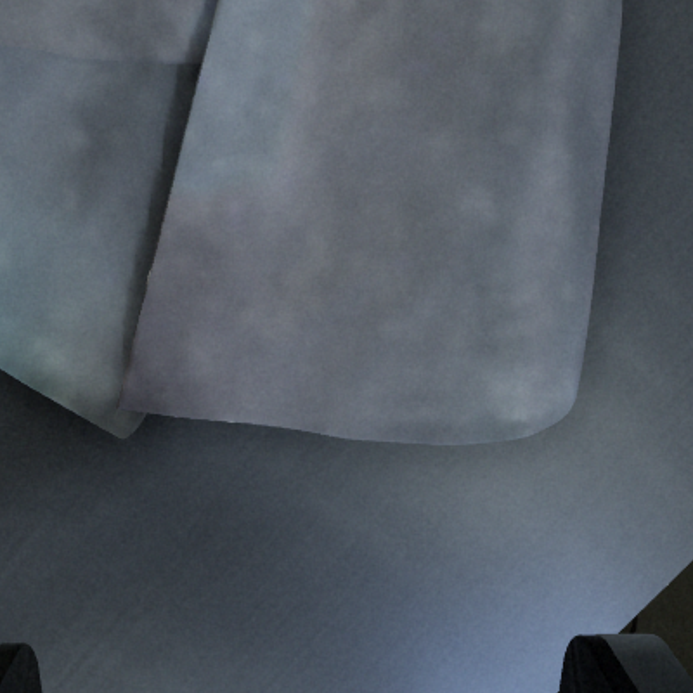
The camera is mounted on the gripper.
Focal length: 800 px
If you stretched a string from point <9, 659> straight to point <453, 357>, how long would it be (centimetres)?
about 12.7 cm

What's the range from the camera to point <312, 184> (centimetres)?
about 16.8 cm

What's the 3D distance point <267, 371> to point <628, 541> (centimetres)?
about 11.2 cm

Find the depth of point <628, 541>. Use centimetres.
about 21.9 cm

Looking at this photo, is point <9, 659> farther from the camera than point <267, 371>?
no

Guess how far point <543, 413> is from the lens. Use centimetres.
about 18.2 cm

